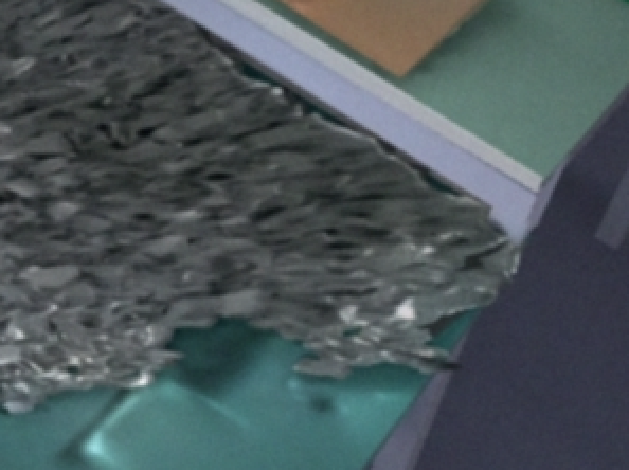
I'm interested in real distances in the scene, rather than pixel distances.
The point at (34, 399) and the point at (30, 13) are 0.4 m apart.
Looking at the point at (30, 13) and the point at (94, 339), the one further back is the point at (30, 13).
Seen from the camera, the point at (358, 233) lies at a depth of 1.4 m.
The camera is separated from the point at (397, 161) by 1.5 m.
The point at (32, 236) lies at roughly 1.4 m from the camera.
